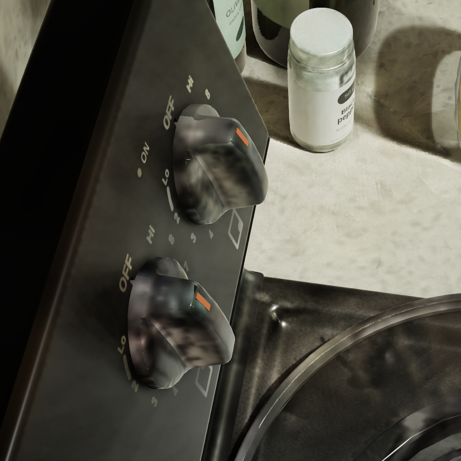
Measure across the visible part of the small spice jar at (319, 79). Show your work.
Real size ≈ 4.5 cm
Edge pixels: (287, 79), (355, 79)
Apparent size = 355 - 287 = 68 px
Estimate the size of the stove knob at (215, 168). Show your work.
Real size ≈ 4.9 cm
Edge pixels: (190, 104), (231, 208)
Apparent size = √((231 - 190)² + (208 - 104)²) = 112 px
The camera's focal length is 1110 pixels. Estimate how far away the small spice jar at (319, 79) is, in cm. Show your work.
Distance from the camera = focal length × real size / apparent size = 1110 × 4.5 / 68 = 73.5 cm
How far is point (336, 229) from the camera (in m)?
0.751
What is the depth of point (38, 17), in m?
0.601
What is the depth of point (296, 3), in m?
0.759
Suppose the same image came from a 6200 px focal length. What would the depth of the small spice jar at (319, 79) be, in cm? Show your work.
Distance from the camera = focal length × real size / apparent size = 6200 × 4.5 / 68 = 410.3 cm
